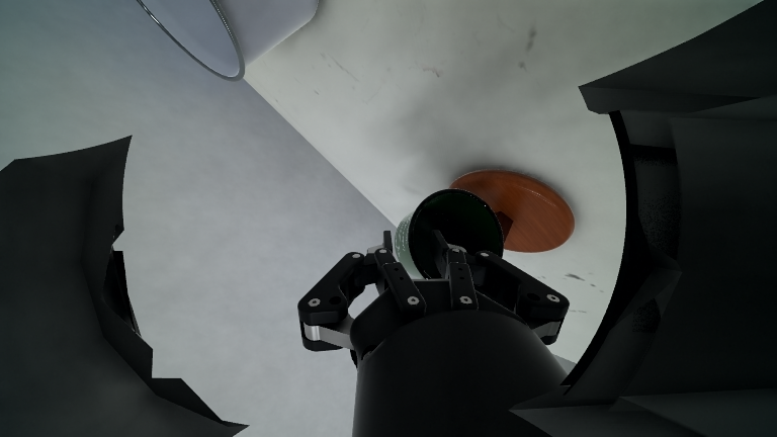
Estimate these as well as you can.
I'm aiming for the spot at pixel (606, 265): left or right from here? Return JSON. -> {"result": "right"}
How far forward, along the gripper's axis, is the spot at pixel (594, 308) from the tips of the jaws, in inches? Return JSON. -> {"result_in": 4}
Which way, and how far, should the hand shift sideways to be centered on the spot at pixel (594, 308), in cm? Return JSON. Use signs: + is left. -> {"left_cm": -32}
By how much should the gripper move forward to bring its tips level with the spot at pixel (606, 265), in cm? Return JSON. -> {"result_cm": 4}
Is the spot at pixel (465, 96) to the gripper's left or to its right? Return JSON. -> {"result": "right"}
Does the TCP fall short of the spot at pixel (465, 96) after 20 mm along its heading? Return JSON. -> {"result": true}
